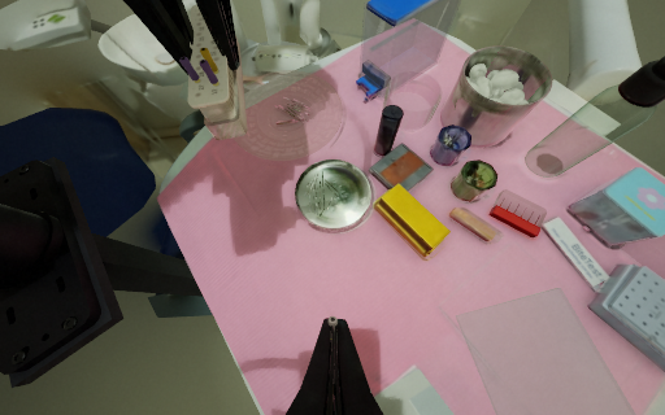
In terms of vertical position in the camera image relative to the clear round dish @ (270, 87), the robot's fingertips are further down.
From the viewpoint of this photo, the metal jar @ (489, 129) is 9 inches away.
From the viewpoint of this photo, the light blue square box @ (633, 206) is 7 inches away.
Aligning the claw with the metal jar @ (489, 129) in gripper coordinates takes 6 inches to the right and 2 inches up.
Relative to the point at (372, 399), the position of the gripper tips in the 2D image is higher.
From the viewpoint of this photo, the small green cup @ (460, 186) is 9 inches away.
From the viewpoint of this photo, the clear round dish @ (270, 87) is 11 inches away.
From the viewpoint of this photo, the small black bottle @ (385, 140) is 9 inches away.
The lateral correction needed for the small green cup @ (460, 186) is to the right.
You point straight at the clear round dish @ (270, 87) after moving 3 inches to the left and 3 inches up.
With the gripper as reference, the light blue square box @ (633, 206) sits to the right.
